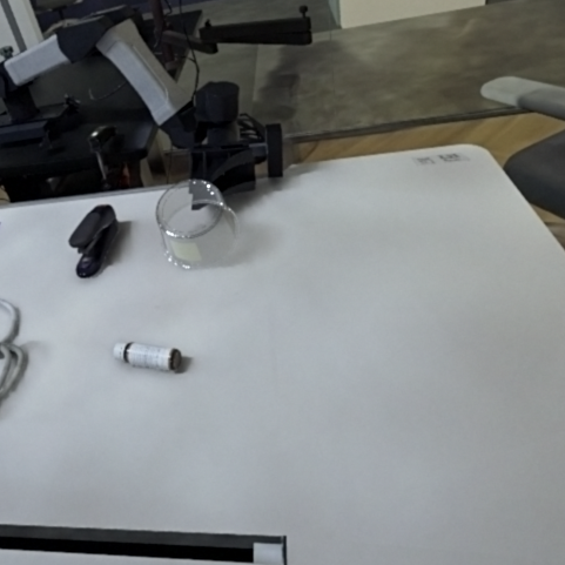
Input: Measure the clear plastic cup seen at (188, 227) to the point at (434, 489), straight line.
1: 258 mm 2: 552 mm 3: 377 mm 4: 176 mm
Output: 3
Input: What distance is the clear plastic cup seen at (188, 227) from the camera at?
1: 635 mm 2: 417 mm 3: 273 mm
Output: 1
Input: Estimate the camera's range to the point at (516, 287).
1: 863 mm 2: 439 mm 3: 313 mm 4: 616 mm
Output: 4
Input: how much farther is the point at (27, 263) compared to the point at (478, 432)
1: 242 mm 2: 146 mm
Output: 1
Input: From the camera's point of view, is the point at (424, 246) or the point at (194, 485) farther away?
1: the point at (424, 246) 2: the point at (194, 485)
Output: 1
